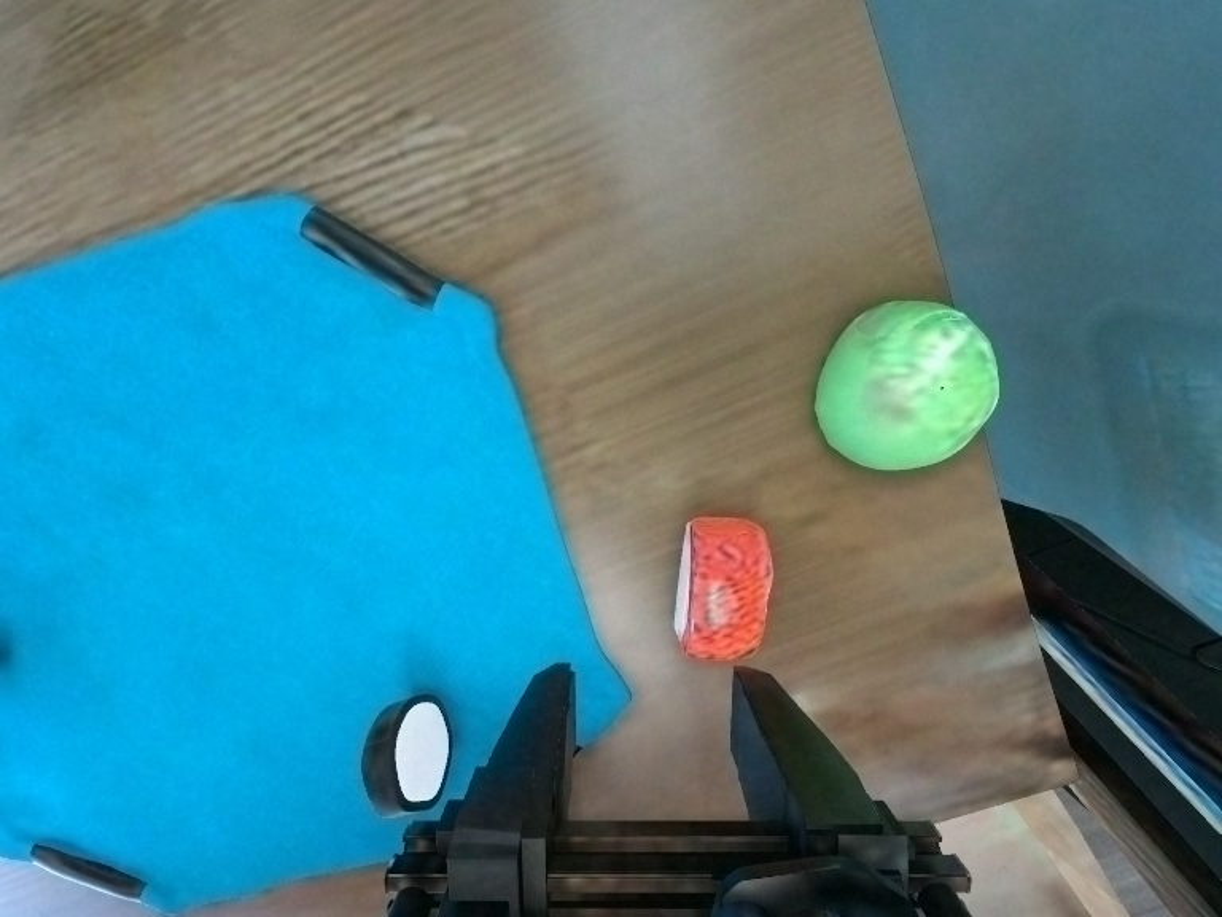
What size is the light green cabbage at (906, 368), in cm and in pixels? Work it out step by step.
Real size ≈ 6.1 cm
Edges: (906, 301), (906, 469)
Size in pixels = 469 - 301 = 168 px
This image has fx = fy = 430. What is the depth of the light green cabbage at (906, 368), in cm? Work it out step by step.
Depth = focal length · real size / size in pixels = 430 · 6.1 / 168 = 15.6 cm
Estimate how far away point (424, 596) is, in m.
0.19
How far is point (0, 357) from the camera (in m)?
0.17
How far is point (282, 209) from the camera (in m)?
0.16
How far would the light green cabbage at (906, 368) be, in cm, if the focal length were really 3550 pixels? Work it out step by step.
Depth = focal length · real size / size in pixels = 3550 · 6.1 / 168 = 128.9 cm
